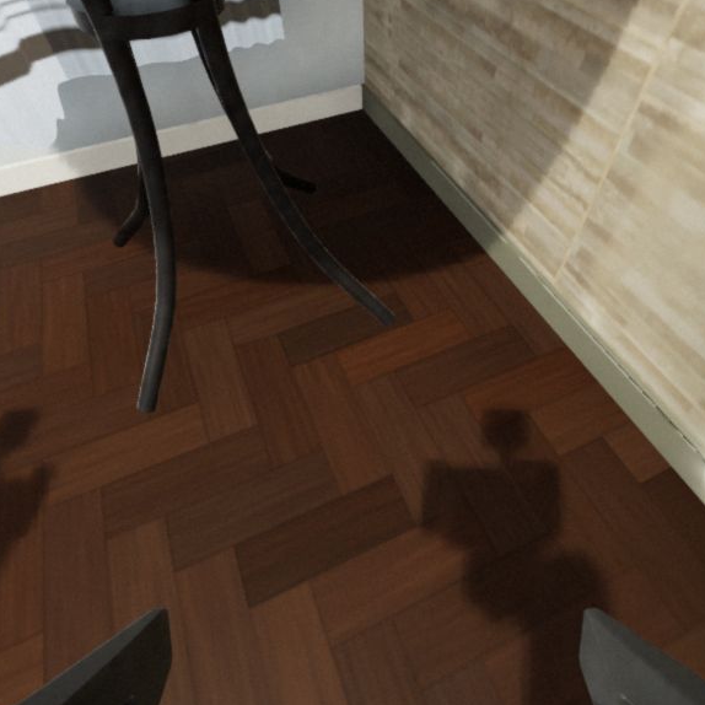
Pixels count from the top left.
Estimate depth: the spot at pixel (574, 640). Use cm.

49 centimeters, roughly.

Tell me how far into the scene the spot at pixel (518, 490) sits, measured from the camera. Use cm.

Looks like 58 centimeters.

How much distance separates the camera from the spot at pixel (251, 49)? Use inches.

Estimated at 36 inches.

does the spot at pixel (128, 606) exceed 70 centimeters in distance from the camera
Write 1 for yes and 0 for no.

0

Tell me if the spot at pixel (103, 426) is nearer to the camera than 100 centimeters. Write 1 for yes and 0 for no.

1

